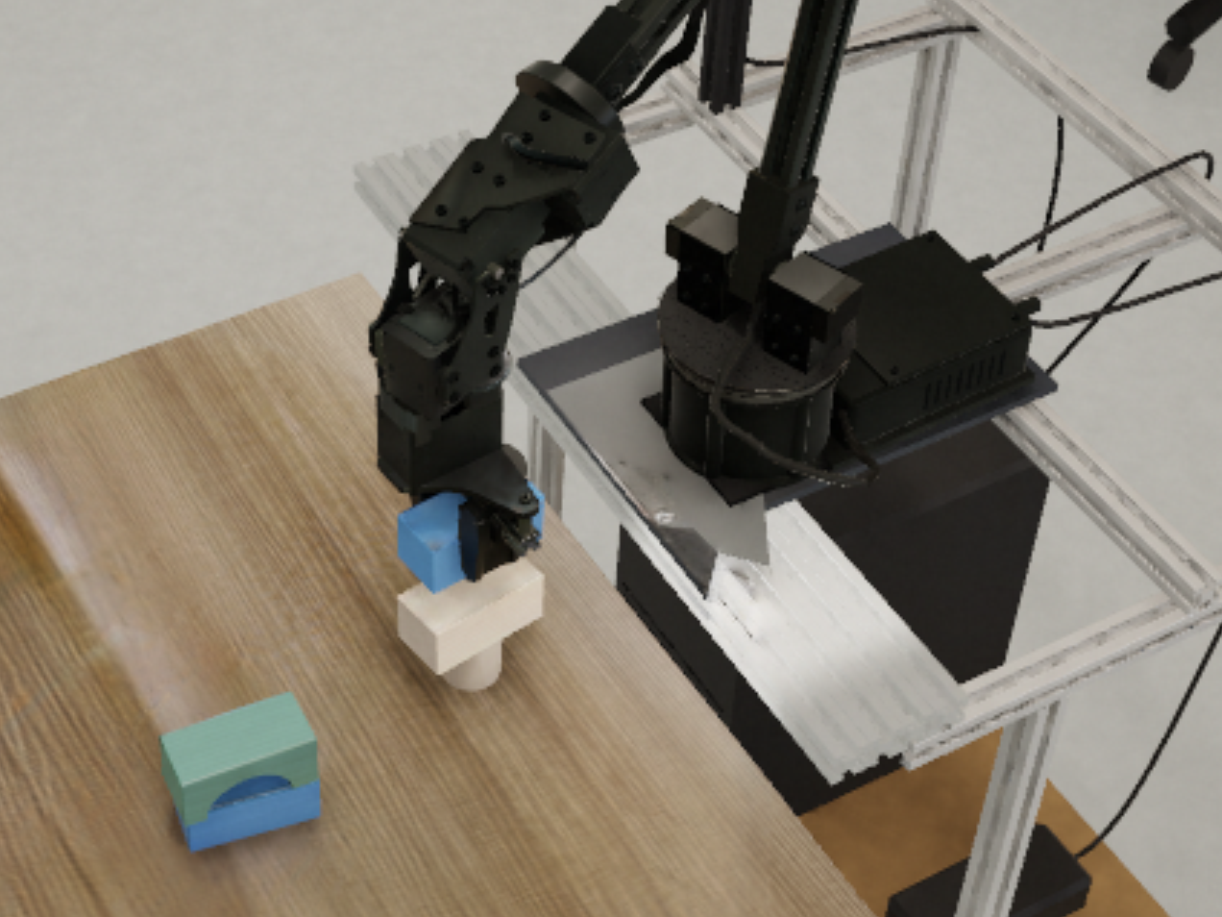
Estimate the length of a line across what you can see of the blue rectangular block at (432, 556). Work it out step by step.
True span ≈ 4.0 cm
Edge pixels: (432, 498), (432, 590)
Span in the image = 590 − 498 = 92 px
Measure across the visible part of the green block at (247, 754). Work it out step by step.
True span ≈ 6.6 cm
Edge pixels: (167, 783), (313, 731)
Span in the image = √((313 − 167)² + (783 − 731)²) = 155 px
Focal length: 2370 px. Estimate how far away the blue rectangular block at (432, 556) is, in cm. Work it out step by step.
Depth = focal length × true span ÷ span in the image = 2370 × 4.0 ÷ 92 = 103.0 cm
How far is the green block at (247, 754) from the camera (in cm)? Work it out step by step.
Depth = focal length × true span ÷ span in the image = 2370 × 6.6 ÷ 155 = 100.9 cm
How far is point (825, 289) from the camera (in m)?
1.142
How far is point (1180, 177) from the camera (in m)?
1.425
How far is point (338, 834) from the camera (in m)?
1.051
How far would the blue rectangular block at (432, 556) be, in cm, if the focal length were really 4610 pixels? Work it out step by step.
Depth = focal length × true span ÷ span in the image = 4610 × 4.0 ÷ 92 = 200.4 cm
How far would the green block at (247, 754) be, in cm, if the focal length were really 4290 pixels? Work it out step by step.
Depth = focal length × true span ÷ span in the image = 4290 × 6.6 ÷ 155 = 182.7 cm
